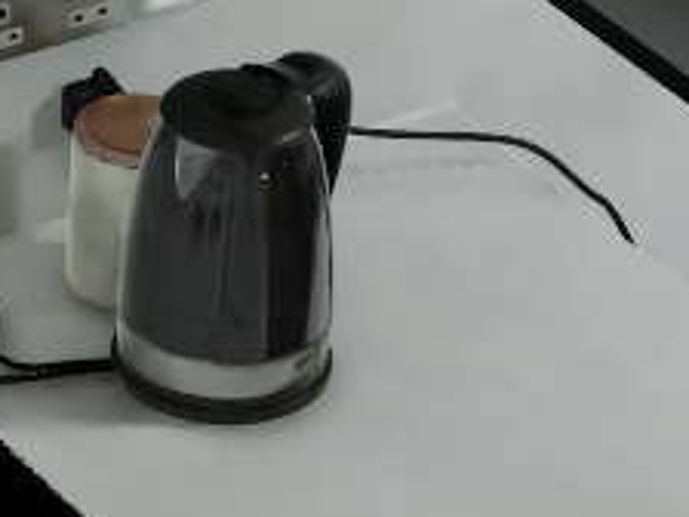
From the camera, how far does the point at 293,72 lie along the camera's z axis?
431.7 cm

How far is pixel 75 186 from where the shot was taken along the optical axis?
4.43m

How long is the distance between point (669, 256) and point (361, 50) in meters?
0.46

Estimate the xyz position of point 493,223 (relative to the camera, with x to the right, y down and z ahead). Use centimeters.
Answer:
(11.7, -2.8, 460.2)

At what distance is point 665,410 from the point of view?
439.2cm

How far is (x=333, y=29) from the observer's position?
4632mm

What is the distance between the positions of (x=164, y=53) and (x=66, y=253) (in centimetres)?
17.2

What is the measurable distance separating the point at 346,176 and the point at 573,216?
184 millimetres

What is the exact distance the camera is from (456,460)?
4.32 metres

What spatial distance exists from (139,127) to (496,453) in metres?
0.37

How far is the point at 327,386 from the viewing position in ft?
14.40

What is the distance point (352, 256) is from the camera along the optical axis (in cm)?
454.6

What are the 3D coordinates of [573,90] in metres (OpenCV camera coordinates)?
(0.188, -0.137, 4.828)

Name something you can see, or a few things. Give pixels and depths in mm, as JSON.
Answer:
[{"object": "kettle", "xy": [262, 253], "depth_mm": 4268}]

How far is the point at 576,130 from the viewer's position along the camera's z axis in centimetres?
485.4
